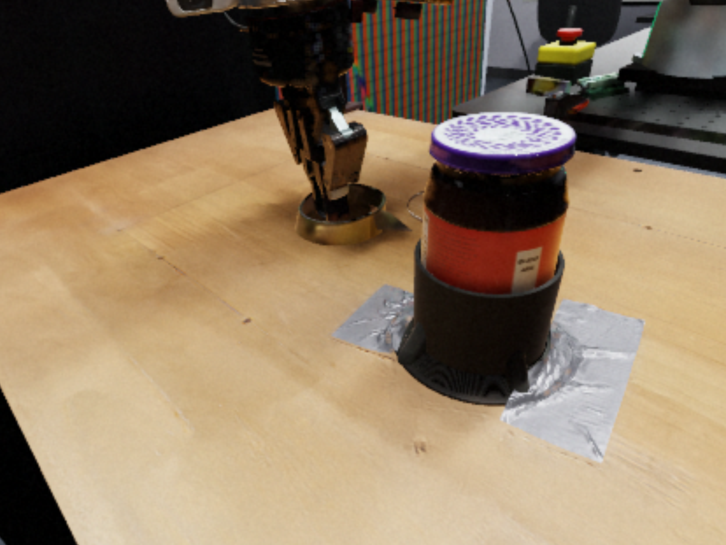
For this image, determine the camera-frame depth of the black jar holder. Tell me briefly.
Around 10.1 inches.
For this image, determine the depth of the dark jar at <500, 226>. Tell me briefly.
Around 8.8 inches.
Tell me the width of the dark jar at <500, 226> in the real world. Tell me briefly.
I'd put it at 2.6 inches.
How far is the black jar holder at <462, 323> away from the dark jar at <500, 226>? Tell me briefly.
About 2.3 inches.
